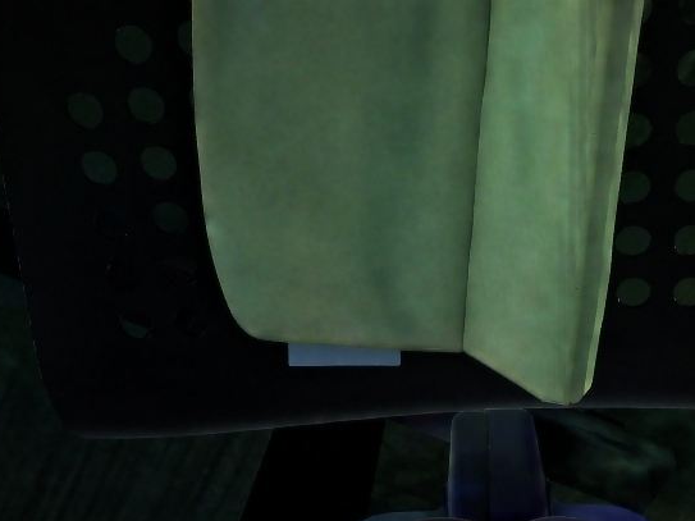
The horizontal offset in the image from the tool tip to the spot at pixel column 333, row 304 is 6 centimeters to the left.
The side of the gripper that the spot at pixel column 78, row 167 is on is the left.
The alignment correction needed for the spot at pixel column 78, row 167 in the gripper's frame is 15 centimeters to the left and 2 centimeters up.
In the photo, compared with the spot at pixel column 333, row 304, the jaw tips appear lower.
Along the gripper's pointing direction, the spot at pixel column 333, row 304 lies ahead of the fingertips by 22 centimeters.
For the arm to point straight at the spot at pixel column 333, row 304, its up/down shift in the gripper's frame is 3 centimeters down.
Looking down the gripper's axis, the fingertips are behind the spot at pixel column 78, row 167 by 22 centimeters.
